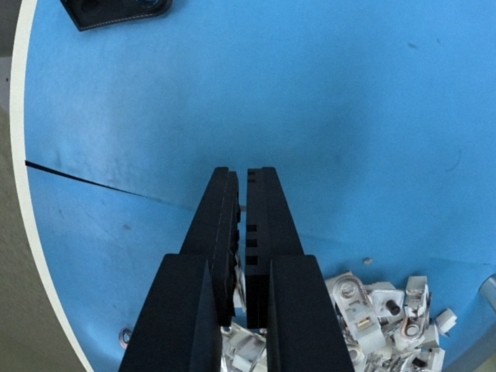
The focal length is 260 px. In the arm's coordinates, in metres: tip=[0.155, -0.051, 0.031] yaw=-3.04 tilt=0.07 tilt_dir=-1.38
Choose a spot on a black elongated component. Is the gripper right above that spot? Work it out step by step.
Black elongated component: at (91, 1)
Spot straight below the gripper: (247, 151)
Gap right in the picture ≈ -0.065 m
Gap up in the picture ≈ 0.071 m
Picture right, in the arm's axes = (cos(yaw), sin(yaw)) = (cos(-3.04), sin(-3.04)) = (-0.995, -0.101)
Picture up, in the arm's axes = (-sin(yaw), cos(yaw)) = (0.101, -0.995)
Move = gap right * picture right + gap up * picture up = -0.065 * (-0.995, -0.101) + 0.071 * (0.101, -0.995) = (0.072, -0.064) m
New position = tip + move = (0.155, -0.051) + (0.072, -0.064) = (0.227, -0.115) m
Distance to move = sqrt(0.072^2 + (-0.064)^2) = 0.096 m
Lined up (within 0.02 m)? 0.096 >= 0.02, so no
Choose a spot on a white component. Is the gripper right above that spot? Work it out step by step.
White component: at (416, 303)
Spot straight below the gripper: (247, 151)
Gap right in the picture ≈ 0.102 m
Gap up in the picture ≈ -0.085 m
Picture right, in the arm's axes = (cos(yaw), sin(yaw)) = (cos(-3.04), sin(-3.04)) = (-0.995, -0.101)
Picture up, in the arm's axes = (-sin(yaw), cos(yaw)) = (0.101, -0.995)
Move = gap right * picture right + gap up * picture up = 0.102 * (-0.995, -0.101) + (-0.085) * (0.101, -0.995) = (-0.110, 0.074) m
New position = tip + move = (0.155, -0.051) + (-0.110, 0.074) = (0.045, 0.023) m
Distance to move = sqrt((-0.110)^2 + 0.074^2) = 0.133 m
Lined up (within 0.02 m)? 0.133 >= 0.02, so no
